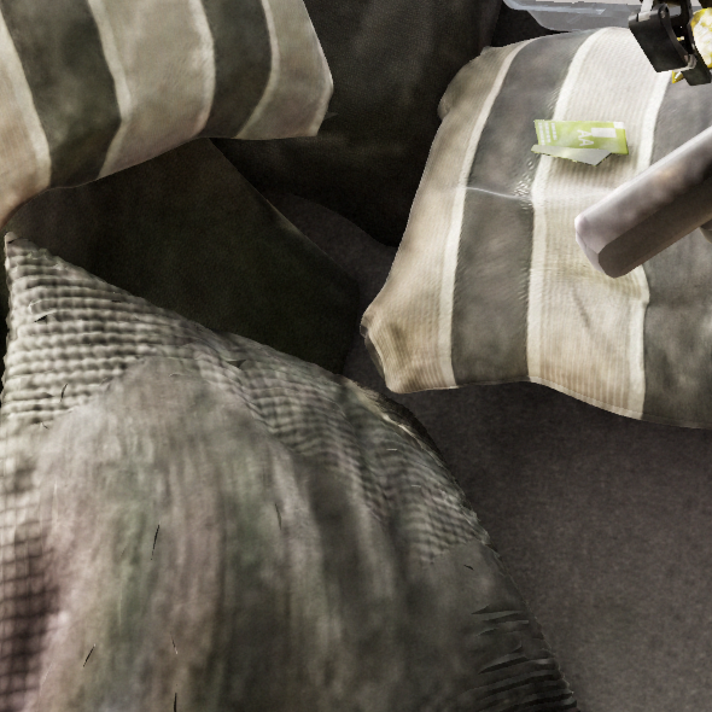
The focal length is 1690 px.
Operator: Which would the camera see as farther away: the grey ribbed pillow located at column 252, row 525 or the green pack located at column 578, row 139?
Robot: The green pack
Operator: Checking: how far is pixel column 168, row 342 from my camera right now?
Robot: 4.5 ft
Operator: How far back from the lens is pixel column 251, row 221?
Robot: 5.3 ft
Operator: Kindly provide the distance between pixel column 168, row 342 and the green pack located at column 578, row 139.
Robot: 1.4 ft
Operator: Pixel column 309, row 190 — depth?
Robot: 5.5 ft
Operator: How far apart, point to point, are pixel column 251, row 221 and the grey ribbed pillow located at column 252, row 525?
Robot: 1.4 ft
